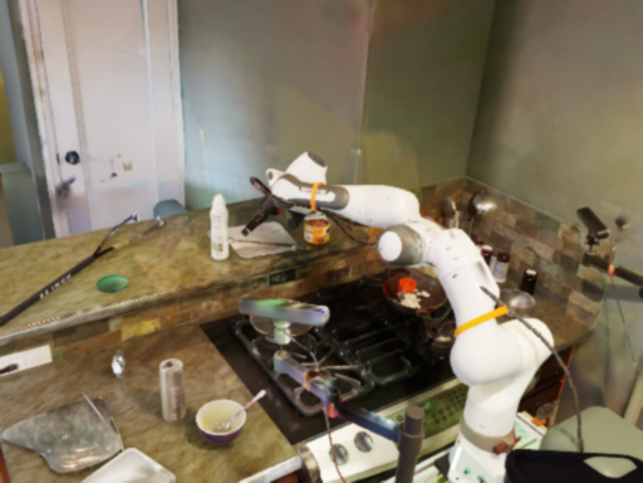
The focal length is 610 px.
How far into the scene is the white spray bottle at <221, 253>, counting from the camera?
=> 1.85 meters
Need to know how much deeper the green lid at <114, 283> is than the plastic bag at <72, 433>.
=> 0.30 meters
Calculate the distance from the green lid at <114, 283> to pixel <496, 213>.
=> 1.33 meters
